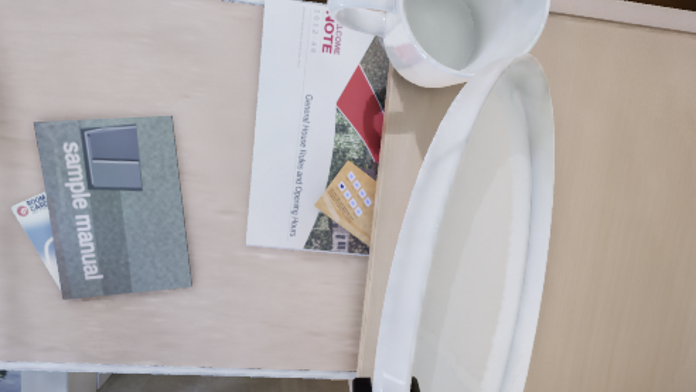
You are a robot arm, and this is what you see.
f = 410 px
Tell me the distance from the viewpoint to the grey booklet @ (112, 241). Use a full sentence. Answer: The distance between the camera and the grey booklet @ (112, 241) comes out to 36.6 centimeters.
Tell me the distance from the viewpoint to the white plate @ (494, 271). Use a full sentence. Answer: The distance between the camera and the white plate @ (494, 271) comes out to 25.0 centimeters.
Tell me the distance from the viewpoint to the point at (19, 13). Use a full sentence. Answer: The distance between the camera and the point at (19, 13) comes out to 34.3 centimeters.
Tell me the distance from the viewpoint to the point at (551, 321). Use a full sentence. Answer: The distance between the camera and the point at (551, 321) comes out to 37.8 centimeters.
Tell me the distance from the viewpoint to the point at (575, 382). Use a full sentence. Answer: The distance between the camera and the point at (575, 382) comes out to 38.8 centimeters.
Tell me the distance from the viewpoint to the point at (300, 246). Use a full sentence. Answer: The distance between the camera and the point at (300, 246) comes out to 38.3 centimeters.
More than 60 centimeters between the camera and the point at (576, 317)? (yes/no) Answer: No
The point at (169, 196) — depth? Use a full sentence. Answer: The range from the camera to the point at (169, 196) is 36.7 centimeters.
